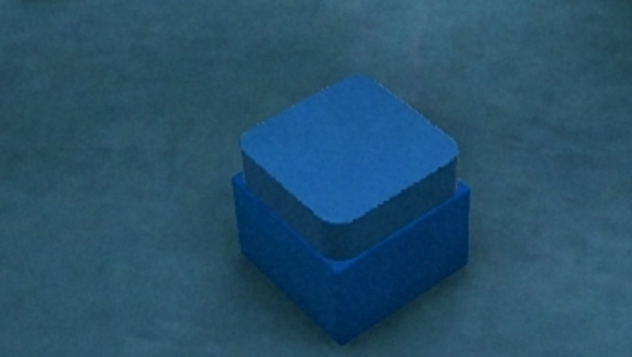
Q: Which has the larger distance to the camera, the surface at [208, 192] or the blue block at [368, 232]? Answer in JSON.
A: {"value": "surface at [208, 192]"}
Q: Depth to the surface at [270, 275], please. [inches] Answer in JSON.
A: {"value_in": 21.2}
Q: Is the separation between the surface at [612, 201] and the camera under 12 inches? Answer in JSON.
A: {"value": false}
Q: Please determine whether the surface at [607, 271] is closer to the camera than the surface at [109, 80]. Answer in JSON.
A: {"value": true}
